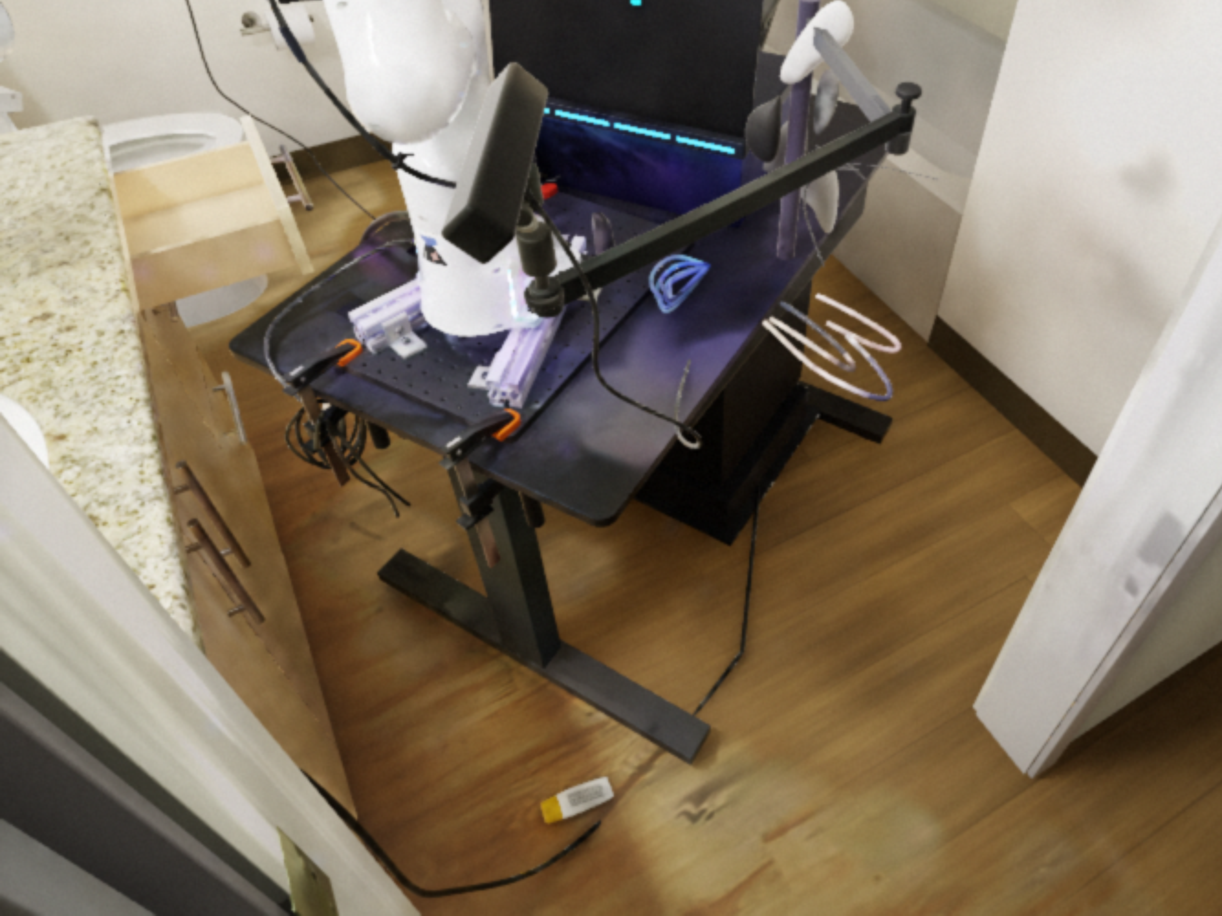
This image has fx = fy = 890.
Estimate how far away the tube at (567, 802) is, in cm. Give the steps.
True size ≈ 11.5 cm
Edge pixels: (542, 813), (609, 786)
Apparent size = √((609 - 542)² + (813 - 786)²) = 72 px
Distance = focal length × true size / apparent size = 890 × 11.5 / 72 = 142.2 cm
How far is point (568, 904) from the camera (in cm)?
134.8
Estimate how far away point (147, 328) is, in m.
1.253
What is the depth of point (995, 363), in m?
2.029
